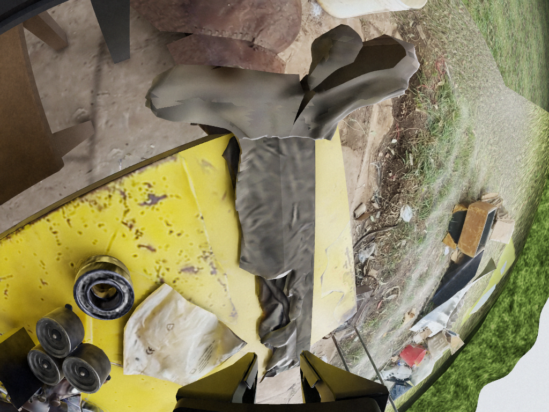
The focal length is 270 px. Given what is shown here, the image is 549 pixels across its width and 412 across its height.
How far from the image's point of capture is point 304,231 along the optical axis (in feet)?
0.952

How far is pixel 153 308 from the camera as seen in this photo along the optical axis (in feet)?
0.776

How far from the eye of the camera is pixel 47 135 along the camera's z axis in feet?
0.725

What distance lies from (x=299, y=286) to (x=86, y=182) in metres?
0.613

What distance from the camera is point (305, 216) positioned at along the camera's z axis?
28.4 centimetres

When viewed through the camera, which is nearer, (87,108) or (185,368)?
(185,368)

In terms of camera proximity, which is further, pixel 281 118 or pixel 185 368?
pixel 185 368

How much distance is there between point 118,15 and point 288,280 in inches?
15.31

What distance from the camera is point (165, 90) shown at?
11.5 cm

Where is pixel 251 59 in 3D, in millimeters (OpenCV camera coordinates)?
(-54, -343, 574)

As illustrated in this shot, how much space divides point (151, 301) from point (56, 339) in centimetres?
10.3

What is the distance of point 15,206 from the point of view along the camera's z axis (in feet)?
1.632

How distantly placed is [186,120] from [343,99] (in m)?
0.110

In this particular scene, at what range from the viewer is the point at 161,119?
64.4cm

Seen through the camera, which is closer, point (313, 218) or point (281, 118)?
point (281, 118)

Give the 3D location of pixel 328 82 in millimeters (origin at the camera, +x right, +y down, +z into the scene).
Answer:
(36, -82, 166)

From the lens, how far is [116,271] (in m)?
0.188
